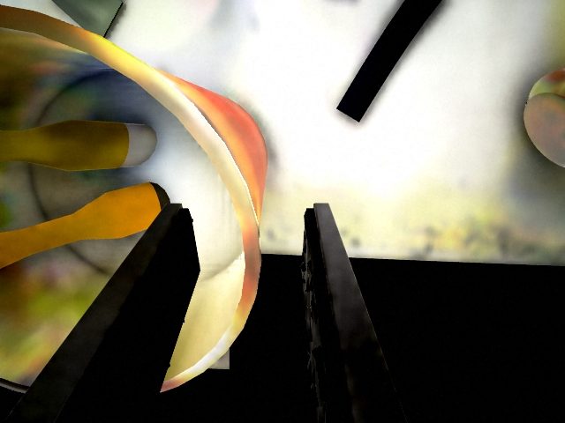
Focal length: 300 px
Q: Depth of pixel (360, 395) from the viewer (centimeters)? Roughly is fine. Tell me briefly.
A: Relative to the camera, pixel (360, 395) sits at a depth of 4 cm.
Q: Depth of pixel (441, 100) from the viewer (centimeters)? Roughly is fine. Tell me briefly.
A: Relative to the camera, pixel (441, 100) sits at a depth of 19 cm.
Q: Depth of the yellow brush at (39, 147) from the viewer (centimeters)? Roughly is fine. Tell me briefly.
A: Relative to the camera, the yellow brush at (39, 147) sits at a depth of 9 cm.
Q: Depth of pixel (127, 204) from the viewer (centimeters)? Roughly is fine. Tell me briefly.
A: Relative to the camera, pixel (127, 204) sits at a depth of 12 cm.
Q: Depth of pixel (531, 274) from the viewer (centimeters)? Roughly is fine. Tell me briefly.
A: Relative to the camera, pixel (531, 274) sits at a depth of 24 cm.
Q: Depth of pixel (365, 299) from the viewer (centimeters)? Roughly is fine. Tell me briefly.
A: Relative to the camera, pixel (365, 299) sits at a depth of 25 cm.
